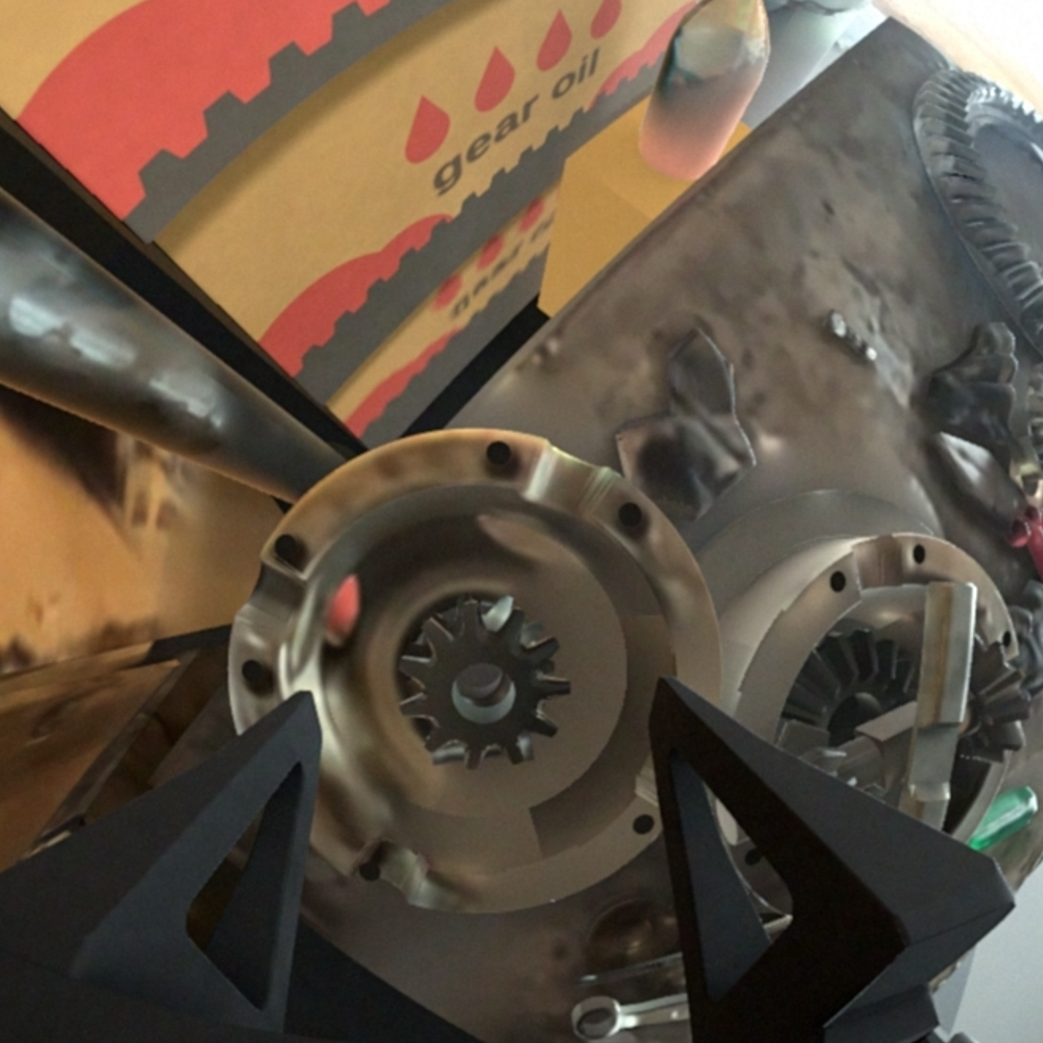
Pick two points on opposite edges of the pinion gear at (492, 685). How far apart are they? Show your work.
Actual size ≈ 5.1 cm
Endpoints: (423, 685), (570, 685)
Size in the image = 570 - 423 = 147 px
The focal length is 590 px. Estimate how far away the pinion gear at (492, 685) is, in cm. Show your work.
Depth = focal length × actual size / size in the image = 590 × 5.1 / 147 = 20.5 cm
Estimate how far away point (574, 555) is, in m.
0.21
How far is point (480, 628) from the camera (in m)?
0.20
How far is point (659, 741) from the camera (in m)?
0.11
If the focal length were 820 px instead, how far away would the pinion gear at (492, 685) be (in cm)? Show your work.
Depth = focal length × actual size / size in the image = 820 × 5.1 / 147 = 28.4 cm
